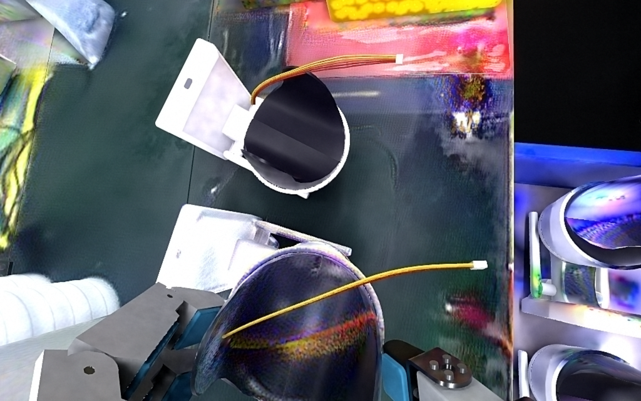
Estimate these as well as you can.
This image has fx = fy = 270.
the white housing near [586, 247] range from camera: 32.2 cm.
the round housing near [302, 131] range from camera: 27.2 cm.
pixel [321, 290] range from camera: 18.1 cm.
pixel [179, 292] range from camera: 14.2 cm.
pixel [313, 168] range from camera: 26.6 cm.
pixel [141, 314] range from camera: 10.8 cm.
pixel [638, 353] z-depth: 39.3 cm.
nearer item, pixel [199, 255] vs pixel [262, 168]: Pixel [262, 168].
